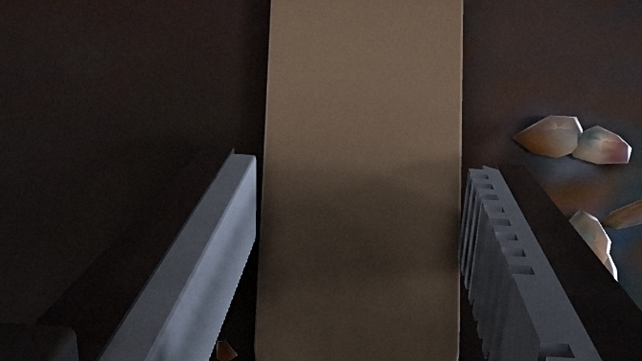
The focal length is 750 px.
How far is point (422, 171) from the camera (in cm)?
10.2
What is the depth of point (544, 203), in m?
0.08
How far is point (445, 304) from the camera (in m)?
0.10
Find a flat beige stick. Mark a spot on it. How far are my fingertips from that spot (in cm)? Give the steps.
Where the fingertips would meet: pixel (362, 203), depth ≈ 9.8 cm
Flat beige stick: pixel (353, 328), depth ≈ 9.6 cm
Forward = object depth − fingertip depth = 9.6 − 9.8 = -0.2 cm
Right of the fingertips ≈ -0.1 cm
Down from the fingertips ≈ 1.6 cm
Straight-line distance = √(forward² + right² + down²) = √((-0.2)² + (-0.1)² + 1.6²) = 1.6 cm
